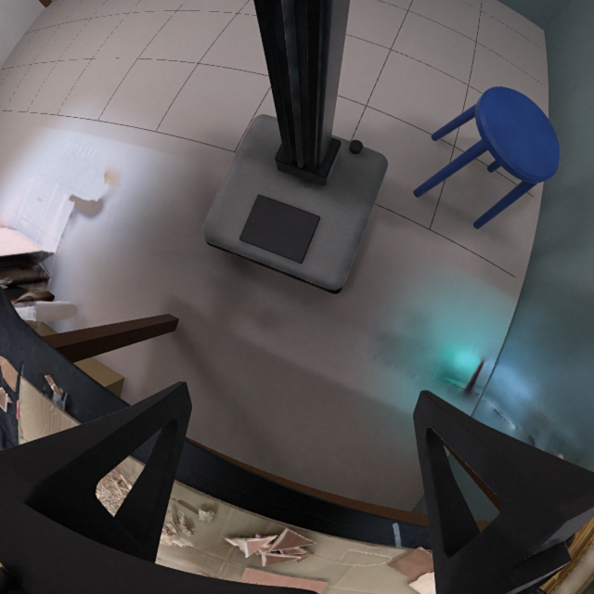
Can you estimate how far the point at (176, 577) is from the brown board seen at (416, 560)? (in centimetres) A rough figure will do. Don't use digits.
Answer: Forty-six centimetres
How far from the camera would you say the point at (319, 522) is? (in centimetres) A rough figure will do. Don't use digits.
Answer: Thirty centimetres
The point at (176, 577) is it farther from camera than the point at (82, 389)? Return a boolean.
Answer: False
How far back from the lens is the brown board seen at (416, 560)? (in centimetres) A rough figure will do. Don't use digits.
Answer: Twenty-eight centimetres
